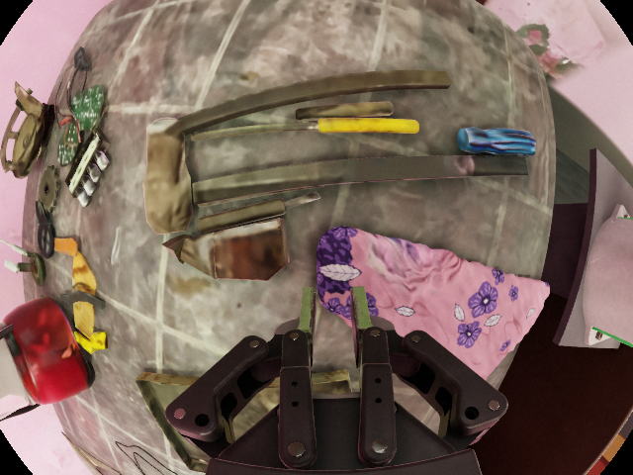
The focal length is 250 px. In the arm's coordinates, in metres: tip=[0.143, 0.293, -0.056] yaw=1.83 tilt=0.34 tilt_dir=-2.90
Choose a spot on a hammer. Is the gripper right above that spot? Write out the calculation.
Hammer: at (177, 216)
Where the gripper would land: (332, 293)
Offset right in the image ≈ -0.109 m
Offset up in the image ≈ 0.060 m
Image right, in the arm's axes = (cos(yaw), sin(yaw)) = (cos(1.83), sin(1.83)) = (-0.256, 0.967)
Image up, in the arm's axes = (-sin(yaw), cos(yaw)) = (-0.967, -0.256)
Move = offset right × image right + offset up × image up = -0.109 × (-0.256, 0.967) + 0.060 × (-0.967, -0.256) = (-0.030, -0.121) m
New position = tip + move = (0.143, 0.293) + (-0.030, -0.121) = (0.113, 0.172) m
Distance to move = √((-0.030)² + (-0.121)²) = 0.125 m
Lined up (within 0.02 m)? 0.125 ≥ 0.02, so no
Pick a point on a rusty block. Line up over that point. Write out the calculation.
Rusty block: at (263, 245)
Where the gripper would land: (332, 293)
Offset right in the image ≈ -0.047 m
Offset up in the image ≈ 0.035 m
Image right, in the arm's axes = (cos(yaw), sin(yaw)) = (cos(1.83), sin(1.83)) = (-0.256, 0.967)
Image up, in the arm's axes = (-sin(yaw), cos(yaw)) = (-0.967, -0.256)
Move = offset right × image right + offset up × image up = -0.047 × (-0.256, 0.967) + 0.035 × (-0.967, -0.256) = (-0.022, -0.054) m
New position = tip + move = (0.143, 0.293) + (-0.022, -0.054) = (0.121, 0.239) m
Distance to move = √((-0.022)² + (-0.054)²) = 0.058 m
Lined up before moving (within 0.02 m)? 0.058 ≥ 0.02, so no
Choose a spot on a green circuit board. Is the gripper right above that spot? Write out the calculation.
Green circuit board: at (92, 116)
Where the gripper would land: (332, 293)
Offset right in the image ≈ -0.256 m
Offset up in the image ≈ 0.185 m
Image right, in the arm's axes = (cos(yaw), sin(yaw)) = (cos(1.83), sin(1.83)) = (-0.256, 0.967)
Image up, in the arm's axes = (-sin(yaw), cos(yaw)) = (-0.967, -0.256)
Move = offset right × image right + offset up × image up = -0.256 × (-0.256, 0.967) + 0.185 × (-0.967, -0.256) = (-0.113, -0.295) m
New position = tip + move = (0.143, 0.293) + (-0.113, -0.295) = (0.030, -0.002) m
Distance to move = √((-0.113)² + (-0.295)²) = 0.316 m
Lined up (within 0.02 m)? 0.316 ≥ 0.02, so no
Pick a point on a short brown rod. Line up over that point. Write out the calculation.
Short brown rod: at (328, 110)
Where the gripper would land: (332, 293)
Offset right in the image ≈ 0.002 m
Offset up in the image ≈ 0.134 m
Image right, in the arm's axes = (cos(yaw), sin(yaw)) = (cos(1.83), sin(1.83)) = (-0.256, 0.967)
Image up, in the arm's axes = (-sin(yaw), cos(yaw)) = (-0.967, -0.256)
Move = offset right × image right + offset up × image up = 0.002 × (-0.256, 0.967) + 0.134 × (-0.967, -0.256) = (-0.130, -0.032) m
New position = tip + move = (0.143, 0.293) + (-0.130, -0.032) = (0.013, 0.261) m
Distance to move = √((-0.130)² + (-0.032)²) = 0.134 m
Lined up before moving (within 0.02 m)? 0.134 ≥ 0.02, so no
